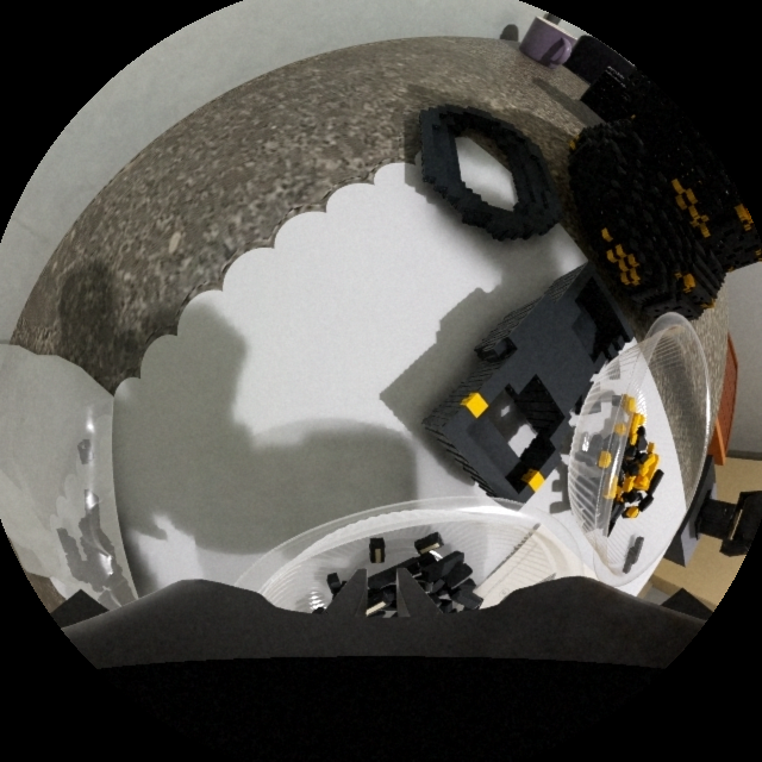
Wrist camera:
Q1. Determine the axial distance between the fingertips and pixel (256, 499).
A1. Around 2.5 cm forward.

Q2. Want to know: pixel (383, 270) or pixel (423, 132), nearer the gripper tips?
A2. It would be pixel (383, 270).

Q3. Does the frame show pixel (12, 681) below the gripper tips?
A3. Yes.

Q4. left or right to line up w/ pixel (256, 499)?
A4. I'm going with left.

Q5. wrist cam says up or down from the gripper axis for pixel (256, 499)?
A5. Up, in its own frame.

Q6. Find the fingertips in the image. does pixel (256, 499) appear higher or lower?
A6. Pixel (256, 499) is higher in the image.

